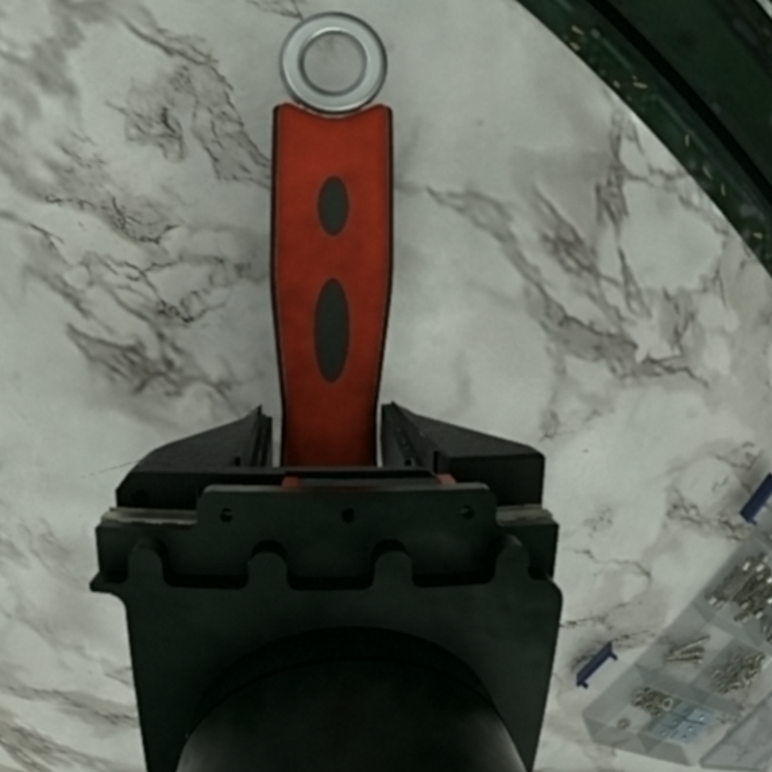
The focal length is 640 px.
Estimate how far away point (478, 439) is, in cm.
13.6
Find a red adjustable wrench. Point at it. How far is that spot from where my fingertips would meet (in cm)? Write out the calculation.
Where the fingertips would meet: pixel (328, 449), depth ≈ 19.9 cm
Red adjustable wrench: pixel (332, 284), depth ≈ 17.2 cm
Forward = object depth - fingertip depth = 17.2 - 19.9 = -2.7 cm
Right of the fingertips ≈ 0.0 cm
Down from the fingertips ≈ -4.9 cm
Straight-line distance = √(forward² + right² + down²) = √((-2.7)² + 0.0² + (-4.9)²) = 5.6 cm
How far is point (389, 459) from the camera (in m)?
0.172
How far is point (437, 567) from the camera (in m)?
0.103
